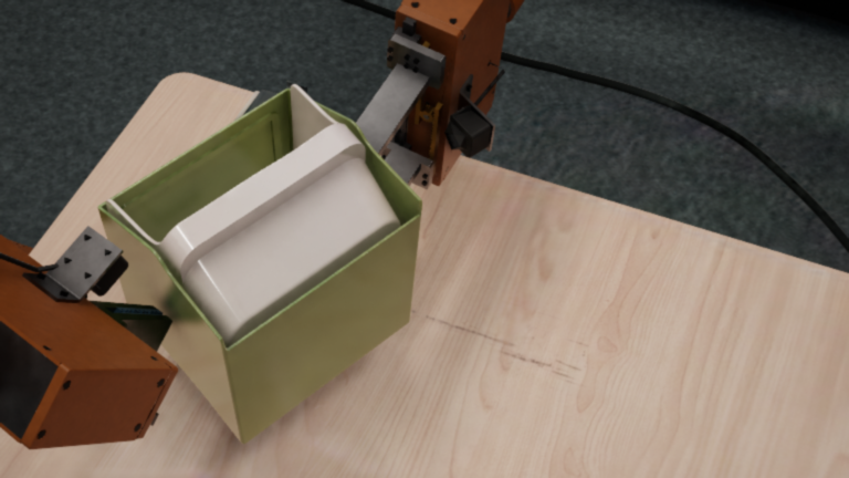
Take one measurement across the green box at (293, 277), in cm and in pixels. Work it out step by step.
True size ≈ 17.1 cm
Endpoints: (195, 145), (355, 361)
Apparent size = √((355 - 195)² + (361 - 145)²) = 269 px
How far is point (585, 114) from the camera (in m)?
1.939
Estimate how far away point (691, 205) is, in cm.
183.3
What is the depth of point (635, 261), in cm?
99.0
